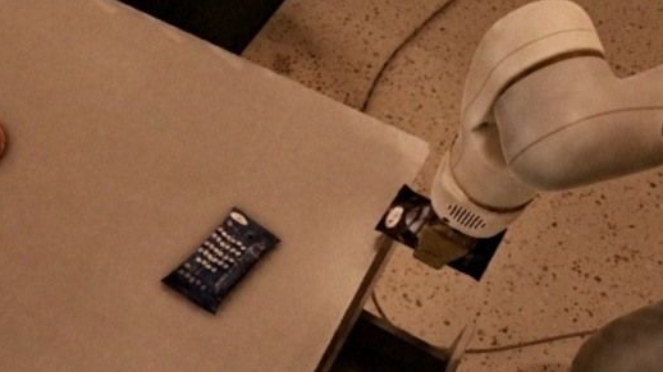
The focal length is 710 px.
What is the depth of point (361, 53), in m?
2.100
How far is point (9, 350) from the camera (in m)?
0.703
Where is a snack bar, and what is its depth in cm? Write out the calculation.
Location: (220, 251)
Edge pixels: (187, 298), (255, 222)
Size in the image = √((255 − 187)² + (298 − 222)²) = 102 px
Actual size ≈ 11.6 cm
Distance from the camera = focal length × actual size / size in the image = 710 × 11.6 / 102 = 80.7 cm
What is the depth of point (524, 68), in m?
0.454
